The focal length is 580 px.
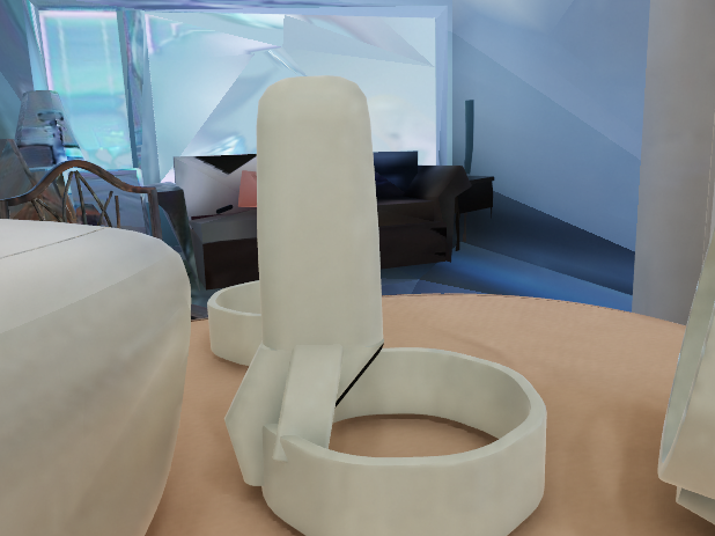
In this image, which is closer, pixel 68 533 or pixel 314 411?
pixel 68 533

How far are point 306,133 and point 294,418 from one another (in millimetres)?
79

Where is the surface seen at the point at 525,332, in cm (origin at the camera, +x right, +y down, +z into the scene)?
(9.7, 3.8, 34.1)

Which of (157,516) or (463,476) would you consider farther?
(157,516)

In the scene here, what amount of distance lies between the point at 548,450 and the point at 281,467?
0.329 ft

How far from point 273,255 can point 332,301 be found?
0.070ft

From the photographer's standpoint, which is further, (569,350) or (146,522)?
(569,350)

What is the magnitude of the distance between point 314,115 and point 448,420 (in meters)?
0.136

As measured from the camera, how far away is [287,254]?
164mm

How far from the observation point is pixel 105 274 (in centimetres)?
11.4

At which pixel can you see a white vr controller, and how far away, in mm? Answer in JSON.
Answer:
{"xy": [370, 498], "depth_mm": 148}

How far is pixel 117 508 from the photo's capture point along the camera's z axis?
12.6 cm

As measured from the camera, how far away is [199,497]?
18.5 cm

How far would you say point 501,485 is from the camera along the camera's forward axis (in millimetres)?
154

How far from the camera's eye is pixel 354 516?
0.493 feet

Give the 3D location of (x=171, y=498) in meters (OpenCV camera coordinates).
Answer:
(-0.059, 0.073, 0.185)

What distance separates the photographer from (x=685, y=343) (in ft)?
0.654

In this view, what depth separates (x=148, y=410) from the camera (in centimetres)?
14.2
